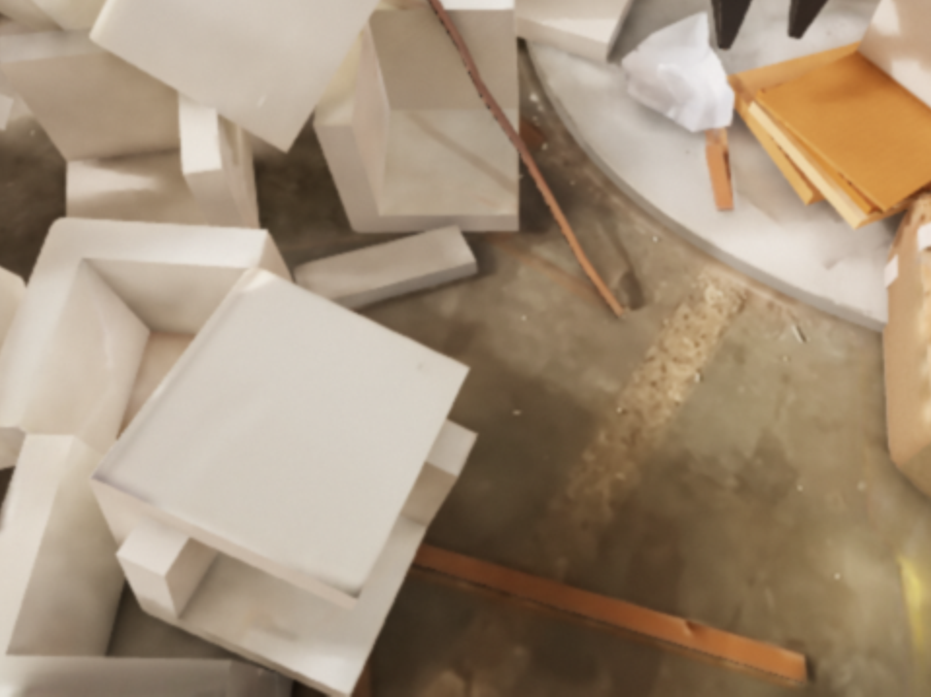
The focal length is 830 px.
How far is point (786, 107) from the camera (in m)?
0.751
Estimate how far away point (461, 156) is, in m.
0.787
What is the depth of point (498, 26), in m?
0.719
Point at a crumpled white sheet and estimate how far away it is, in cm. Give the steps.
Location: (663, 70)
Endpoints: (628, 96), (722, 66)
Size in pixels = √((722 − 628)² + (96 − 66)²) = 99 px
Real size ≈ 10.3 cm
Distance from the camera = focal length × real size / size in pixels = 830 × 10.3 / 99 = 86.4 cm
